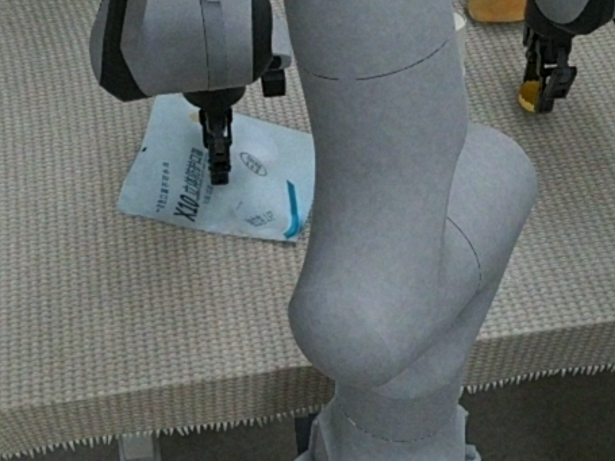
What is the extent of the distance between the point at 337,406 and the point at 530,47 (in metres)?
0.607

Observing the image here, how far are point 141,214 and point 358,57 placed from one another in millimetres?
683

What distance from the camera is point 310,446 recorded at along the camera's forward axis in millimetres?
1138

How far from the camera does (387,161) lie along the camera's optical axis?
0.786 meters

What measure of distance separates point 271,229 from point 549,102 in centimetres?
38.4

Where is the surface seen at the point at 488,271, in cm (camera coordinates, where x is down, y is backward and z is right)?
(3.1, -89.5, 13.7)

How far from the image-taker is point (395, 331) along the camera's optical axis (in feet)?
2.685

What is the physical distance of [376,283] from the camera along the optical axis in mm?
813

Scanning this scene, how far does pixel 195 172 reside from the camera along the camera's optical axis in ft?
4.605

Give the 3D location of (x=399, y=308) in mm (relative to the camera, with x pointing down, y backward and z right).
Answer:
(55, -818, 64)

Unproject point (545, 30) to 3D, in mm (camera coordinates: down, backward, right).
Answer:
(-232, -1368, 275)

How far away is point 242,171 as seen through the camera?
55.31 inches

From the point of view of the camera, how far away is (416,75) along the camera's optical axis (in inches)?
29.63

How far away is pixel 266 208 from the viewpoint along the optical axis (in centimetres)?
137.5

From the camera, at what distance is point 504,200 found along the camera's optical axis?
0.895 metres
